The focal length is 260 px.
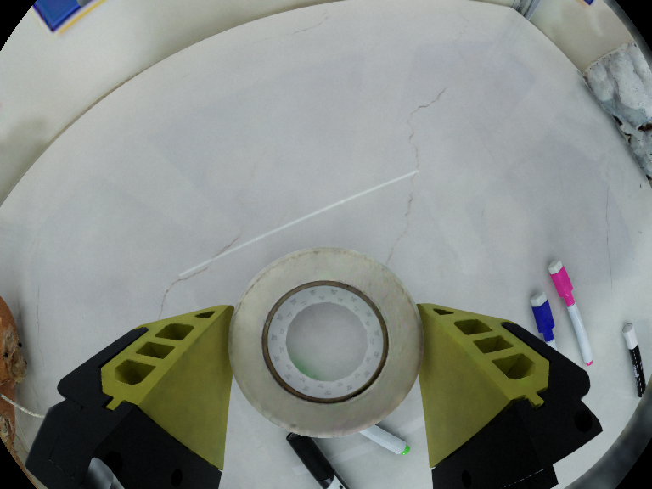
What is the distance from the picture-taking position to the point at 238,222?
177 millimetres

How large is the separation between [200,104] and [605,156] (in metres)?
0.510

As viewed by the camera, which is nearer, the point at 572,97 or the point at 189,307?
the point at 189,307

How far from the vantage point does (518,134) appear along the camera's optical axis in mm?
196

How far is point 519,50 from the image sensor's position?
238 millimetres

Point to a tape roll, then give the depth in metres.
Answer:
(371, 404), 0.074 metres

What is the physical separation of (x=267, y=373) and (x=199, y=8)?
38.2 centimetres

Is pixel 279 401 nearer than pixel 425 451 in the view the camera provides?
Yes

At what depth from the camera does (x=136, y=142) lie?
0.652ft

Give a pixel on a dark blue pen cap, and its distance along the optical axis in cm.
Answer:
(541,301), 14.9 cm

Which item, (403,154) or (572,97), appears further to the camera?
(572,97)

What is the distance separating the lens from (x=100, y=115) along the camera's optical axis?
0.214m

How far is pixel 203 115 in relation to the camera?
20.2 cm

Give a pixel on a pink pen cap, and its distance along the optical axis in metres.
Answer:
(565,291), 0.150 metres

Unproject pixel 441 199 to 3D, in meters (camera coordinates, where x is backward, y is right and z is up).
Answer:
(-0.179, 0.086, 0.034)

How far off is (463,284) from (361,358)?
0.286 ft

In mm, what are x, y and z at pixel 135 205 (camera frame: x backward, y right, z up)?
(-182, -165, 34)

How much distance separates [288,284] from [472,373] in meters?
0.065

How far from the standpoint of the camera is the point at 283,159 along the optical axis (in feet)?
0.616

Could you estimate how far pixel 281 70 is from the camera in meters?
0.213
